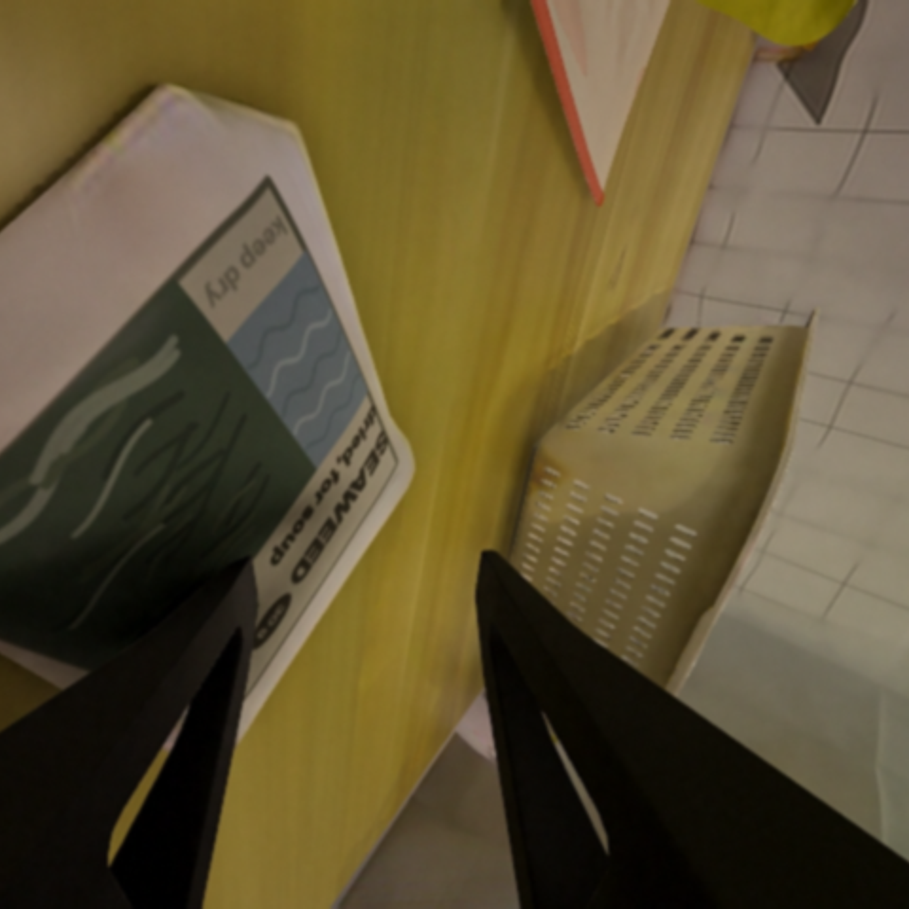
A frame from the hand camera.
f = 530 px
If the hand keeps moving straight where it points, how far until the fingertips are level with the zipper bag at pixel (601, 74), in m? The zipper bag at pixel (601, 74): 0.145 meters.
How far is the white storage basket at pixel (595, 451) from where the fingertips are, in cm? I'd put it at 18.4 centimeters.
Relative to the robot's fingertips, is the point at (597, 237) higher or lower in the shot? The point at (597, 237) is higher in the shot.
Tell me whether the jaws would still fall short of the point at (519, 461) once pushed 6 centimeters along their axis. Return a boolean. true
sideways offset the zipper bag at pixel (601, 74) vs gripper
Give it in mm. From here, 82 millimeters to the right.
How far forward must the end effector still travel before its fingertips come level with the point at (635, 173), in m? The point at (635, 173) is 0.224 meters ahead.
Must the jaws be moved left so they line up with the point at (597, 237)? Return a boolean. false
